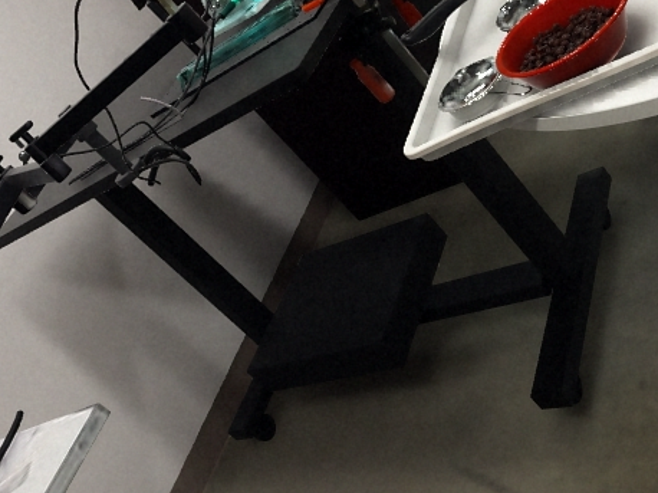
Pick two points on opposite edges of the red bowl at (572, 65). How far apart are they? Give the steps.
True span ≈ 15.1 cm
Edge pixels: (498, 70), (626, 6)
Apparent span = √((626 - 498)² + (70 - 6)²) = 143 px
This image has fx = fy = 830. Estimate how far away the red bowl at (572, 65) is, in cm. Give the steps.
Distance = focal length × true span / apparent span = 830 × 15.1 / 143 = 87.6 cm
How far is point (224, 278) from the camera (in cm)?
220.6
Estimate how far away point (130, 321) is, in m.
2.226
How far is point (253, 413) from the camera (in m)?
2.144
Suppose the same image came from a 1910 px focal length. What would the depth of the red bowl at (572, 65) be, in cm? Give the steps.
Distance = focal length × true span / apparent span = 1910 × 15.1 / 143 = 201.7 cm
